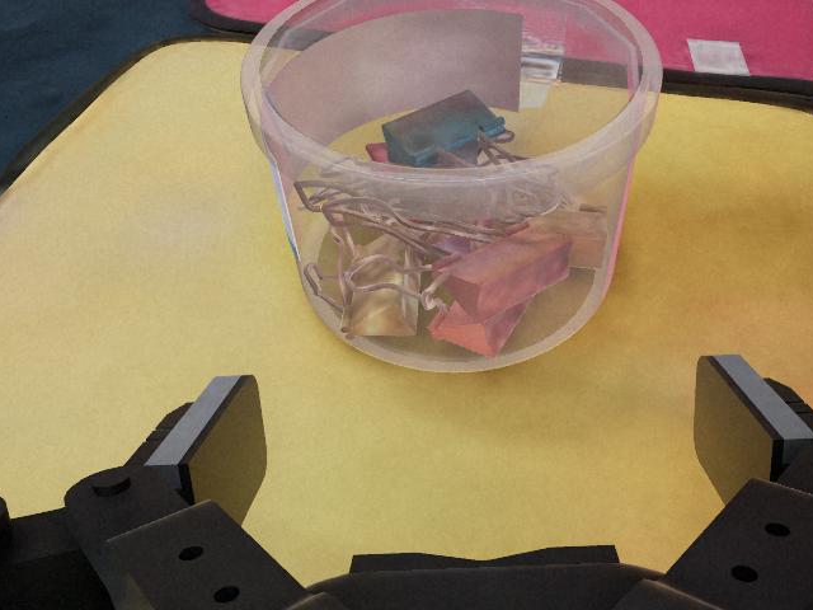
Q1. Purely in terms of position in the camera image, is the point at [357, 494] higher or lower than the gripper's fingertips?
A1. lower

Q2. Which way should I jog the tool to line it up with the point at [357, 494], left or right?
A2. left

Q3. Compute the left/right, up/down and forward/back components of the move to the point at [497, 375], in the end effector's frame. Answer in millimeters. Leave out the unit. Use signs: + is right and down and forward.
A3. 6, 13, 43

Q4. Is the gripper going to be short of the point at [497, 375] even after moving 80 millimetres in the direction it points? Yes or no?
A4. no

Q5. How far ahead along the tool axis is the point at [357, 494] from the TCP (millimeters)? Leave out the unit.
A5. 13

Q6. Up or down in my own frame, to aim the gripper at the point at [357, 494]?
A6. down

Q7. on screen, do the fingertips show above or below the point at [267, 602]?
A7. above

